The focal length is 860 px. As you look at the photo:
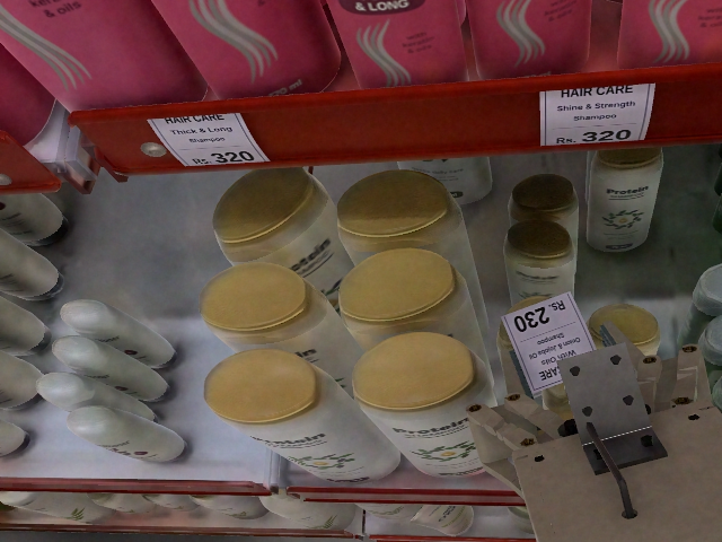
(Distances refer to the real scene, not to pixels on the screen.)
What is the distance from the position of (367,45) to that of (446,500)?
0.397 metres

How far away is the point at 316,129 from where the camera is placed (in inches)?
13.42

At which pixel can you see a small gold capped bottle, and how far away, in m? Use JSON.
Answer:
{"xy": [544, 269], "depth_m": 0.513}

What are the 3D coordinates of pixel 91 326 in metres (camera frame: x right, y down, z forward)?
(-0.179, 0.037, 0.573)

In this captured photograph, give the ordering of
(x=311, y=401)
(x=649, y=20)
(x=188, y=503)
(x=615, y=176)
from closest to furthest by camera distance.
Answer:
(x=649, y=20)
(x=311, y=401)
(x=615, y=176)
(x=188, y=503)

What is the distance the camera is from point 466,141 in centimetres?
34.4

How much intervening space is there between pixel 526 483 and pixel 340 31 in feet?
0.589

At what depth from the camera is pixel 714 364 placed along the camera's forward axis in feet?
1.610

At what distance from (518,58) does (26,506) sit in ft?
2.291

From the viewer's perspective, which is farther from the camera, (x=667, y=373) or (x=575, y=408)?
(x=667, y=373)

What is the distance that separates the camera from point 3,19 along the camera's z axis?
0.292 metres

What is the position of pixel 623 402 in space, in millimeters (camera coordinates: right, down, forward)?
(101, 51, 332)

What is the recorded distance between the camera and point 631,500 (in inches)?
11.72

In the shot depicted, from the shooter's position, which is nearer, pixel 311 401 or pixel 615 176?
pixel 311 401

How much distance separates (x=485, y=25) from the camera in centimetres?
29.6

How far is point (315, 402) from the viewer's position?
415 millimetres

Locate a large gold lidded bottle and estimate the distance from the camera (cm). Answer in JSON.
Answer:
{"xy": [416, 367], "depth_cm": 40.1}

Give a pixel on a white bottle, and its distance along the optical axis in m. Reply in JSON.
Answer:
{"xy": [157, 447], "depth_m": 0.595}

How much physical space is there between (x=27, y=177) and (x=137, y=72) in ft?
0.293

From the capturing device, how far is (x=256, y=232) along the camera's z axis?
0.446 meters
